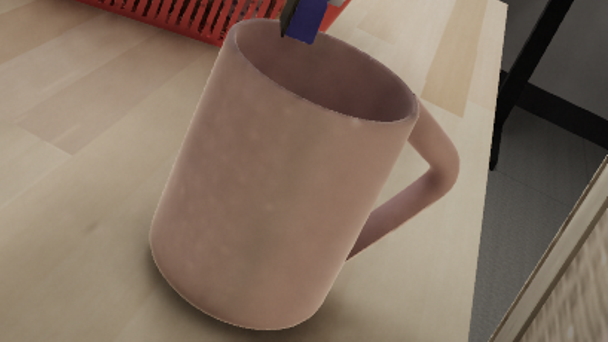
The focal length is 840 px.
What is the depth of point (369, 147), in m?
0.29
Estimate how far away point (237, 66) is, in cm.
29.3
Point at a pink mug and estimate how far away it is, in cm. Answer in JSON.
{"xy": [254, 256], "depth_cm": 30.0}
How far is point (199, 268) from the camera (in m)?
0.31
